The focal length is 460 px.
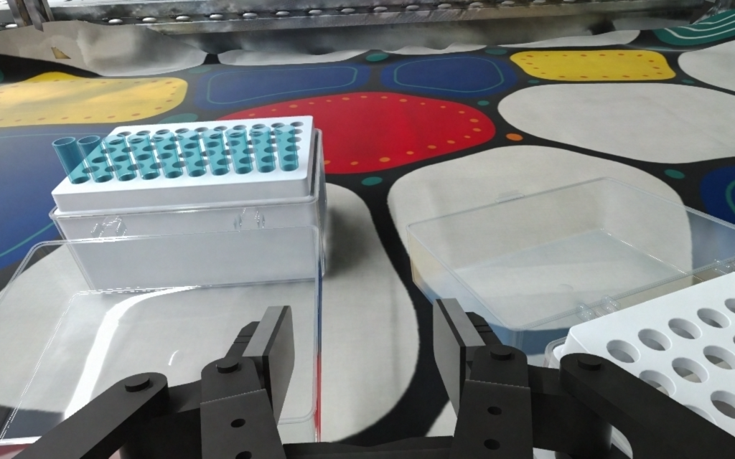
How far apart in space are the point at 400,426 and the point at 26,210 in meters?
0.289

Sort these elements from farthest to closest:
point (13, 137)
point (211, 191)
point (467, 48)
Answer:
point (467, 48) > point (13, 137) > point (211, 191)

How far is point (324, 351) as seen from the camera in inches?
7.90

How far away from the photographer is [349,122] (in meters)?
0.416

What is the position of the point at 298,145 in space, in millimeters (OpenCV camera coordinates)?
(-35, -42, 234)

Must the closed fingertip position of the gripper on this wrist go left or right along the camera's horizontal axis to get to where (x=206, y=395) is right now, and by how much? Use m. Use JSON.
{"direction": "left", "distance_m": 0.033}

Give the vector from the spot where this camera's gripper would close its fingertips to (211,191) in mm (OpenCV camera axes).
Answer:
(-68, -51, 55)

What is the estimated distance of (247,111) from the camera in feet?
1.469

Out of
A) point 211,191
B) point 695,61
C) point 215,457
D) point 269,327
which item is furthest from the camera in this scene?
point 695,61

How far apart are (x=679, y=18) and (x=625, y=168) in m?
0.465

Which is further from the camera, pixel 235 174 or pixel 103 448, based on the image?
pixel 235 174

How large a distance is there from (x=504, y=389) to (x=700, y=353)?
0.222 ft

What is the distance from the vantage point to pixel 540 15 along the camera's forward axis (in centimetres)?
60.5

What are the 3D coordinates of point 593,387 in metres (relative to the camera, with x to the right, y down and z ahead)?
(0.046, 0.032, 0.095)

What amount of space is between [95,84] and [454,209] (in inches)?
18.61

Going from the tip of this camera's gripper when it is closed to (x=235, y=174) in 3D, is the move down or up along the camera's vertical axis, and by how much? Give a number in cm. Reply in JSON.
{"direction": "up", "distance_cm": 5.9}

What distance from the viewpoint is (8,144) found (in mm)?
402

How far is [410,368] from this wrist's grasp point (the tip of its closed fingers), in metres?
0.051

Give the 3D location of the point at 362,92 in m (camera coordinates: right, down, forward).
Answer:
(-0.006, -0.142, 0.481)

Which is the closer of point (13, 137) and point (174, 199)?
point (174, 199)

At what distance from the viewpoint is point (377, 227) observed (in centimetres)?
27.7

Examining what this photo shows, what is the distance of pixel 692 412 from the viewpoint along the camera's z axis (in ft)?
0.281

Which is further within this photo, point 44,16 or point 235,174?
point 44,16

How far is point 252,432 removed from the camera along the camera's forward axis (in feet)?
0.251

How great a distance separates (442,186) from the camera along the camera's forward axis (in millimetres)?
314

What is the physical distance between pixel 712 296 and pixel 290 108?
38.6 centimetres

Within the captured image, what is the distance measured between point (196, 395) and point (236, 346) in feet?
0.079
